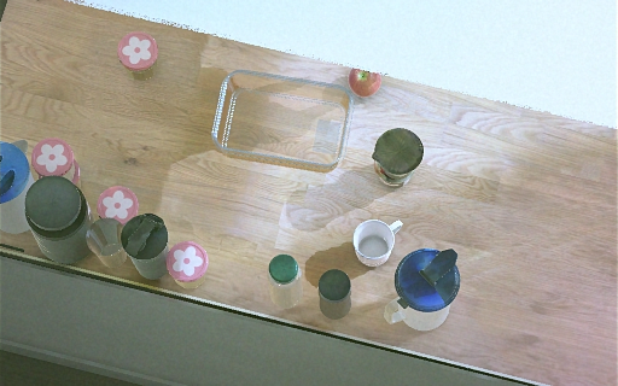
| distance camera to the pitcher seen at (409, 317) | 4.03 m. |
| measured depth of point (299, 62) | 4.28 m. |
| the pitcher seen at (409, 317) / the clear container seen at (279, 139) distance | 0.49 m. |
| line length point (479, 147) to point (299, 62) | 0.43 m. |
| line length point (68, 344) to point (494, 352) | 1.21 m. |
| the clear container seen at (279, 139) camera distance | 4.22 m. |
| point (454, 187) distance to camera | 4.19 m. |
